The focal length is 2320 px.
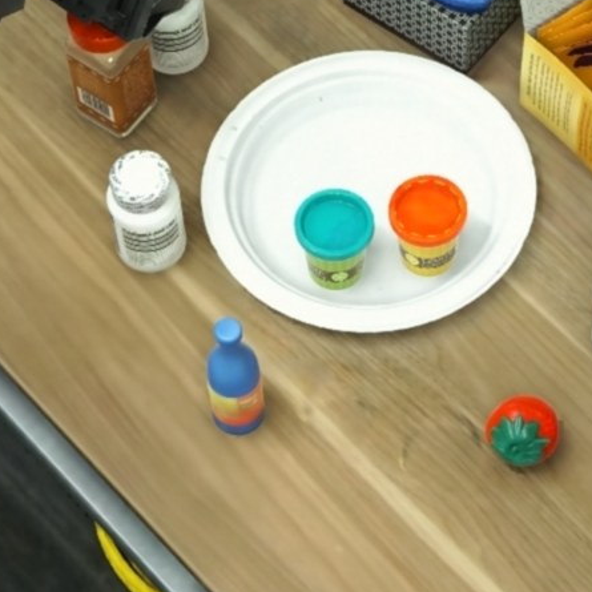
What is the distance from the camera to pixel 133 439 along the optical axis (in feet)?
4.786

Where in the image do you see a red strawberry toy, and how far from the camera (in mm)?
(527, 425), 1406 mm

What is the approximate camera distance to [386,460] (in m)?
1.445

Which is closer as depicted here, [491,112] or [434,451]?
[434,451]

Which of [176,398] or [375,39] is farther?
[375,39]

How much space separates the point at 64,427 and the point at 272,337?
0.145 m

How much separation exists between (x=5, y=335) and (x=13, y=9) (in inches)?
10.35

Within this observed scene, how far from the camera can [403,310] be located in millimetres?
1473

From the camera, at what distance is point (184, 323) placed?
4.919 feet

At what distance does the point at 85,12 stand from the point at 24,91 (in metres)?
0.159

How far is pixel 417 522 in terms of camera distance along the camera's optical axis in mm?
1423

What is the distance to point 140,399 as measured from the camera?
1.473m

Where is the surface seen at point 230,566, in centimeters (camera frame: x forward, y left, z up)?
(141.3, 4.0, -16.5)

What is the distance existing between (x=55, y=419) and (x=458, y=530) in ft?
0.868

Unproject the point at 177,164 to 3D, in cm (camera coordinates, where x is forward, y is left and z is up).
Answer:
(156.1, 8.0, 8.9)

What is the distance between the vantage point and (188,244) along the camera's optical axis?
5.018 ft

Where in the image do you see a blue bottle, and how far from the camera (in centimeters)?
(236, 370), 139.4 centimeters

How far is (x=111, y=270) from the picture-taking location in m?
1.522

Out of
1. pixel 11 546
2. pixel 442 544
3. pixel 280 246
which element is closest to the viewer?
pixel 442 544
